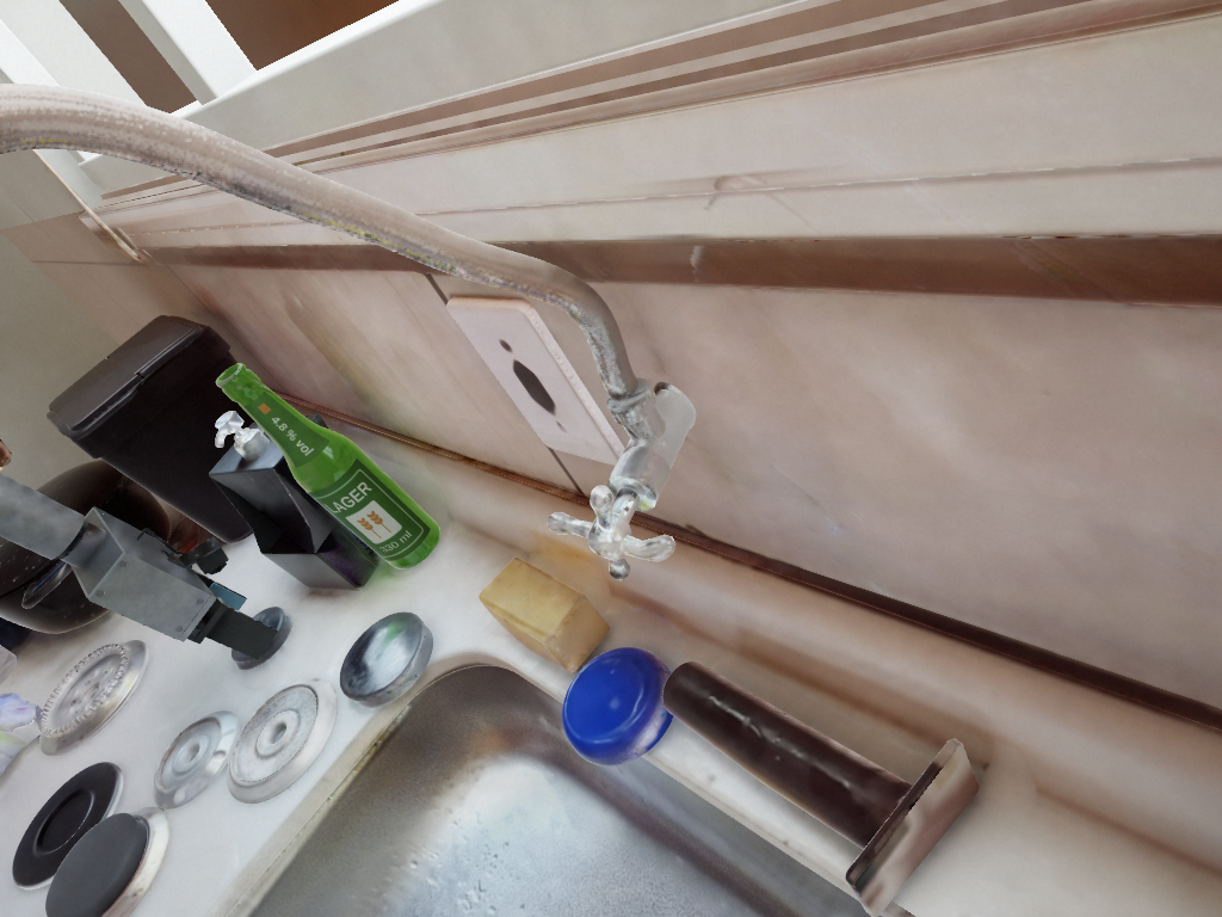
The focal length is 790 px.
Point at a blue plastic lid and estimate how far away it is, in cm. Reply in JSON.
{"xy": [605, 699], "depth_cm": 52.0}
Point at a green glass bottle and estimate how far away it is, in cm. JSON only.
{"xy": [322, 460], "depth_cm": 66.8}
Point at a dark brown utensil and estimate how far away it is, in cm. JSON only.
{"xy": [796, 765], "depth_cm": 40.8}
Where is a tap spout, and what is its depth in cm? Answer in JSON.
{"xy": [124, 130], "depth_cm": 20.1}
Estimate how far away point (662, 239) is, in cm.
28.6
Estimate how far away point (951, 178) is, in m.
0.20
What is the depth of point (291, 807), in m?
0.61
